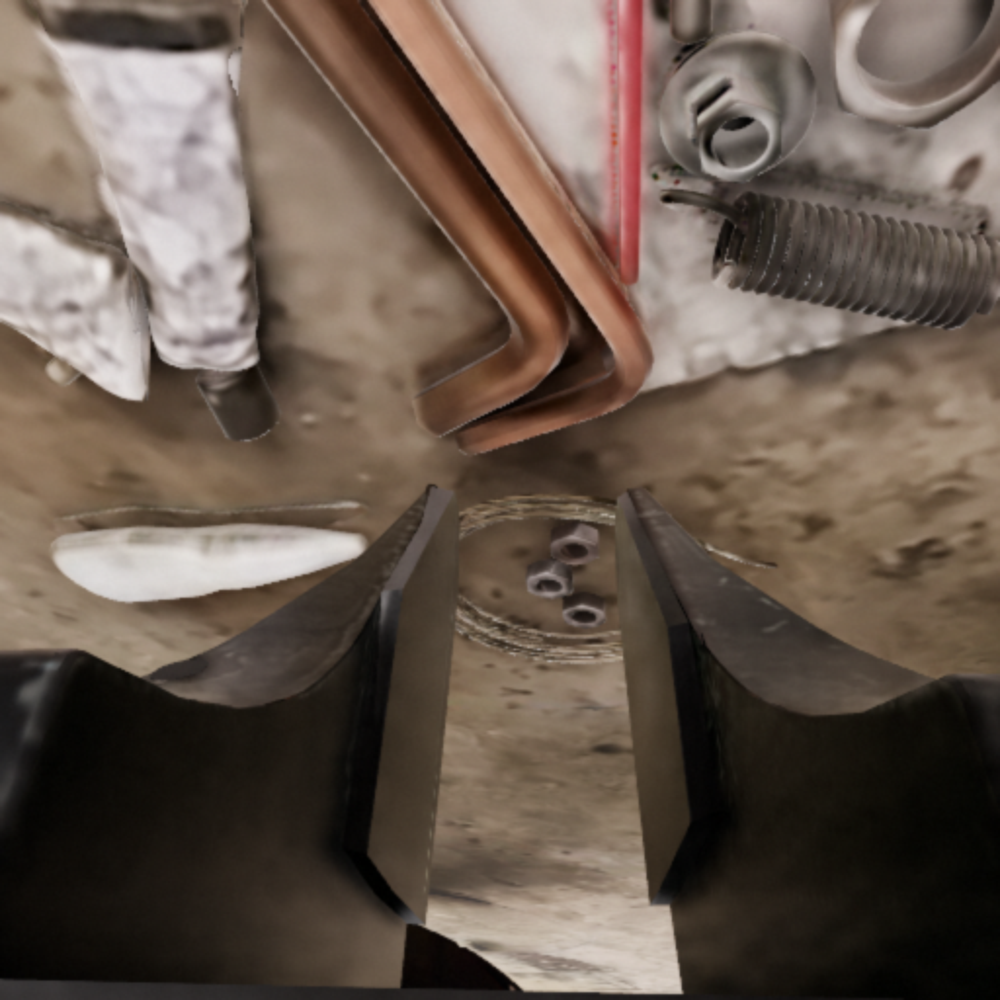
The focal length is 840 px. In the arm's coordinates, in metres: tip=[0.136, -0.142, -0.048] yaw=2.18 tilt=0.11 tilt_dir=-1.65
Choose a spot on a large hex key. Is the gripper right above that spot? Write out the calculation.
Large hex key: pixel (452, 59)
Where the gripper would land: (548, 334)
Offset right in the picture ≈ -0.015 m
Offset up in the picture ≈ 0.054 m
Picture right, in the arm's axes = (cos(yaw), sin(yaw)) = (cos(2.18), sin(2.18)) = (-0.572, 0.820)
Picture up, in the arm's axes = (-sin(yaw), cos(yaw)) = (-0.820, -0.572)
Move = offset right * picture right + offset up * picture up = -0.015 * (-0.572, 0.820) + 0.054 * (-0.820, -0.572) = (-0.036, -0.043) m
New position = tip + move = (0.136, -0.142) + (-0.036, -0.043) = (0.100, -0.185) m
Length of the move = sqrt((-0.036)^2 + (-0.043)^2) = 0.056 m
Lined up (within 0.02 m)? 0.056 >= 0.02, so no
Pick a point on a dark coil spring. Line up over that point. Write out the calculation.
Dark coil spring: pixel (920, 256)
Where the gripper would land: (548, 334)
Offset right in the picture ≈ 0.062 m
Offset up in the picture ≈ 0.023 m
Picture right, in the arm's axes = (cos(yaw), sin(yaw)) = (cos(2.18), sin(2.18)) = (-0.572, 0.820)
Picture up, in the arm's axes = (-sin(yaw), cos(yaw)) = (-0.820, -0.572)
Move = offset right * picture right + offset up * picture up = 0.062 * (-0.572, 0.820) + 0.023 * (-0.820, -0.572) = (-0.054, 0.038) m
New position = tip + move = (0.136, -0.142) + (-0.054, 0.038) = (0.082, -0.104) m
Length of the move = sqrt((-0.054)^2 + 0.038^2) = 0.066 m
Lined up before moving (within 0.02 m)? 0.066 >= 0.02, so no
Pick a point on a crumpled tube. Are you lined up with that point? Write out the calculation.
Crumpled tube: pixel (159, 49)
Where the gripper would land: (548, 334)
Offset right in the picture ≈ -0.065 m
Offset up in the picture ≈ 0.050 m
Picture right, in the arm's axes = (cos(yaw), sin(yaw)) = (cos(2.18), sin(2.18)) = (-0.572, 0.820)
Picture up, in the arm's axes = (-sin(yaw), cos(yaw)) = (-0.820, -0.572)
Move = offset right * picture right + offset up * picture up = -0.065 * (-0.572, 0.820) + 0.050 * (-0.820, -0.572) = (-0.004, -0.082) m
New position = tip + move = (0.136, -0.142) + (-0.004, -0.082) = (0.132, -0.224) m
Length of the move = sqrt((-0.004)^2 + (-0.082)^2) = 0.082 m
Lined up (within 0.02 m)? 0.082 >= 0.02, so no
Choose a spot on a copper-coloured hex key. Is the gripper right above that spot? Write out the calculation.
Copper-coloured hex key: pixel (354, 81)
Where the gripper would land: (548, 334)
Offset right in the picture ≈ -0.030 m
Offset up in the picture ≈ 0.049 m
Picture right, in the arm's axes = (cos(yaw), sin(yaw)) = (cos(2.18), sin(2.18)) = (-0.572, 0.820)
Picture up, in the arm's axes = (-sin(yaw), cos(yaw)) = (-0.820, -0.572)
Move = offset right * picture right + offset up * picture up = -0.030 * (-0.572, 0.820) + 0.049 * (-0.820, -0.572) = (-0.023, -0.053) m
New position = tip + move = (0.136, -0.142) + (-0.023, -0.053) = (0.113, -0.195) m
Length of the move = sqrt((-0.023)^2 + (-0.053)^2) = 0.058 m
Lined up (within 0.02 m)? 0.058 >= 0.02, so no
